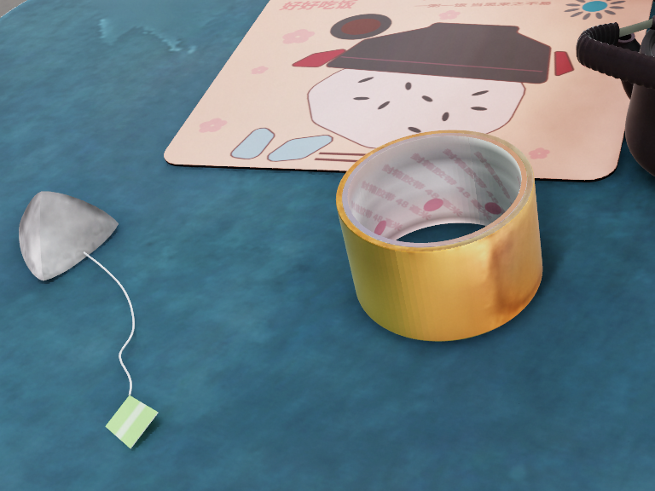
Which is closer: pixel (x=513, y=180), pixel (x=415, y=129)?
pixel (x=513, y=180)
What distance separates the tea bag near (x=46, y=251) from the camera?
60.4 centimeters
For this image, determine the depth of pixel (x=414, y=278).
49.3 centimeters
depth from camera for pixel (x=423, y=329)
51.1 centimeters
What is the depth value of pixel (x=240, y=72)?
73.7 centimeters
Let me know the depth of pixel (x=433, y=27).
73.5 centimeters
